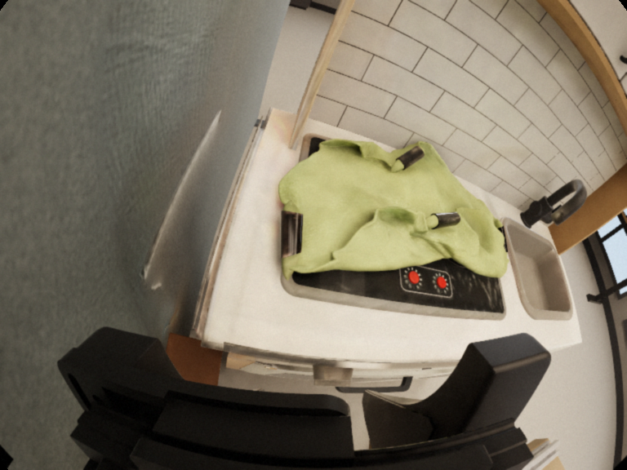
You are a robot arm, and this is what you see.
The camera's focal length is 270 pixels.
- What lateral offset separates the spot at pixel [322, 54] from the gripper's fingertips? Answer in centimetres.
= right: 0.5
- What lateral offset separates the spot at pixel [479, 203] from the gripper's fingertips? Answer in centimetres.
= right: 24.0
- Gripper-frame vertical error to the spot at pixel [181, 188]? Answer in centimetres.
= up: 10.6
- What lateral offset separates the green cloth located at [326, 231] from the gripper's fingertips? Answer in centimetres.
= right: 0.8
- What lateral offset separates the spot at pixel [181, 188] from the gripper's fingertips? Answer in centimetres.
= left: 17.2
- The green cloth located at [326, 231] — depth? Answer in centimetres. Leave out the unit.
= 22.7
